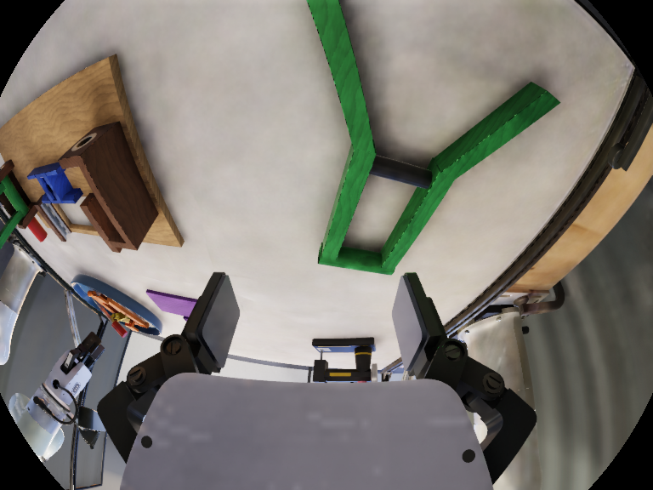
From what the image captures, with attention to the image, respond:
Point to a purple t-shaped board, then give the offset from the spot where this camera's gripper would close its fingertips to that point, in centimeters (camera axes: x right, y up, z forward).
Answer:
[162,303], offset (-26.8, -7.8, 21.2)

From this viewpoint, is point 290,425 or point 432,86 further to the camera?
point 432,86

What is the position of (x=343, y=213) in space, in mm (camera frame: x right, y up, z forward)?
(11, 20, 155)

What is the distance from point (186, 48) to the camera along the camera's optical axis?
0.284 ft

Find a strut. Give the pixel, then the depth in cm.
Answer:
[133,317], 41.7 cm

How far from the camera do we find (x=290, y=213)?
18.2 cm

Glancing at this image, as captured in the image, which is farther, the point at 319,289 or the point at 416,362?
the point at 319,289

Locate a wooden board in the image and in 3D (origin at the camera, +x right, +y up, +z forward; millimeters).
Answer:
[107,160], at (-139, 54, 107)

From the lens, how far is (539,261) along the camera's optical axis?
21.6 cm

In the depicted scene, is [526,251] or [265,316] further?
[265,316]

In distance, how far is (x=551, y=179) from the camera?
12.9 cm

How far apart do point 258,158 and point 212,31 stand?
8.4cm

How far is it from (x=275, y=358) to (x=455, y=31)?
674 mm

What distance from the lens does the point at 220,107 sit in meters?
0.12

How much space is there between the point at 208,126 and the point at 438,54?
134 mm

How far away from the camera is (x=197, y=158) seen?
0.14 metres

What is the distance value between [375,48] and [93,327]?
1679 millimetres

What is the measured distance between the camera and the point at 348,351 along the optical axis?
0.42m

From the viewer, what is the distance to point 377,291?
266mm

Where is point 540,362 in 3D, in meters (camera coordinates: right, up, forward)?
(0.636, -0.350, 0.478)
